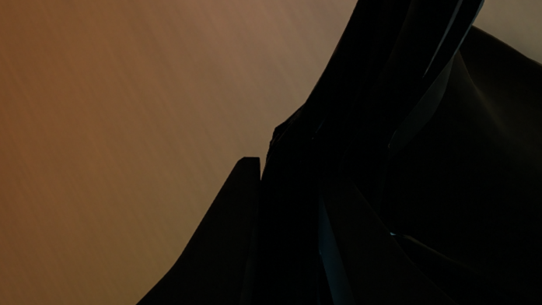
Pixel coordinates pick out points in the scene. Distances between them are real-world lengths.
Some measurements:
What distance separates the spot at <494, 262> from the spot at <157, 275>? Answer in a sentence.
Measured point to point, the spot at <494, 262> and the spot at <157, 275> are 27.6 cm apart.
What is the distance between the spot at <25, 117> and the spot at <309, 107>, measured point to point? Answer in a sentence.
The direct distance between the spot at <25, 117> and the spot at <309, 107> works out to 33.6 cm.
Please tell me the depth of the spot at <494, 262> as seen from the camera. Answer in a sentence.
The spot at <494, 262> appears at a camera distance of 12.0 cm.
